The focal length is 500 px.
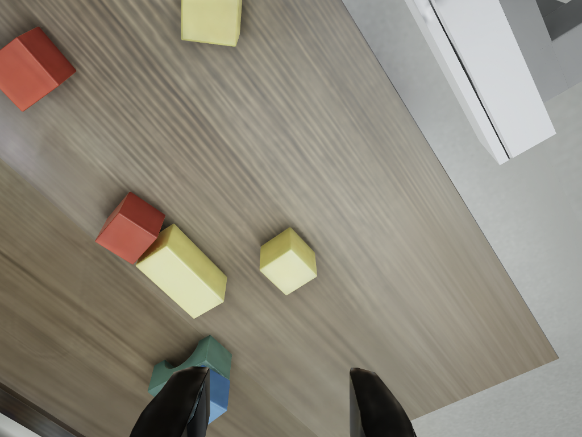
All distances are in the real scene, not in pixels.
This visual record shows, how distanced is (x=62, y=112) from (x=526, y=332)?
1.261ft

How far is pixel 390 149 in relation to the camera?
1.047 feet

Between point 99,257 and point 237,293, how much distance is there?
0.104 metres

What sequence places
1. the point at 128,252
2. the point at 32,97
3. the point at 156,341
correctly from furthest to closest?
the point at 156,341 > the point at 128,252 > the point at 32,97

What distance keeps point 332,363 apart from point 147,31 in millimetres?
296

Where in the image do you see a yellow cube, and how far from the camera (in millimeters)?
(275, 258), 330 millimeters

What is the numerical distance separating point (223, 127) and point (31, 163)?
12.7 centimetres

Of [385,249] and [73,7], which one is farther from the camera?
[385,249]

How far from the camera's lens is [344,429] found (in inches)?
18.66

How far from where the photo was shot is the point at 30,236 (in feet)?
1.146

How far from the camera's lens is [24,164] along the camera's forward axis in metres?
0.319

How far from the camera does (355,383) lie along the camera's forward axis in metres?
0.174

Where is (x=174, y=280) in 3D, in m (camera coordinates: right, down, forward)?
(-0.079, 0.042, 0.337)

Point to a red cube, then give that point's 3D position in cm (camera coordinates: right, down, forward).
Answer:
(138, 234), at (-9.7, 1.0, 31.6)

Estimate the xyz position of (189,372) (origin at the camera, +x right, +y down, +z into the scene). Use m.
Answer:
(-0.037, 0.057, 0.182)

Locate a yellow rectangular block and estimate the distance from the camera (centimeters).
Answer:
(190,276), 33.5 centimeters

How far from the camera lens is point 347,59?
0.945 ft

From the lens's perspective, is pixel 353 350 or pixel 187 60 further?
pixel 353 350

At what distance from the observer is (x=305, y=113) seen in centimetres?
30.5

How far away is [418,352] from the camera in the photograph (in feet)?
1.377
